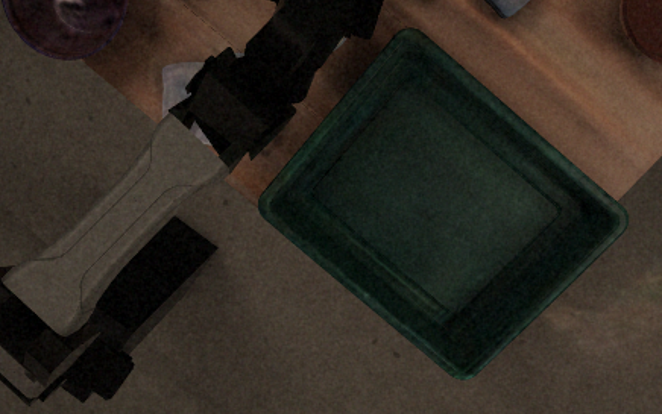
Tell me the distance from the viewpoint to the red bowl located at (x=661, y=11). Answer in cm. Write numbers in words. Seventy centimetres
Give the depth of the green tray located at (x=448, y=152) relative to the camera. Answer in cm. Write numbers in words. Seventy-five centimetres
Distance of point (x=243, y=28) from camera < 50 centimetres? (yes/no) No
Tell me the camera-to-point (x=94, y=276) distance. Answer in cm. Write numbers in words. Forty-six centimetres
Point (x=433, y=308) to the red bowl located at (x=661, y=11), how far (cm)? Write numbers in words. Forty-four centimetres
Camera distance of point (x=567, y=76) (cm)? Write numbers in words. Seventy-two centimetres
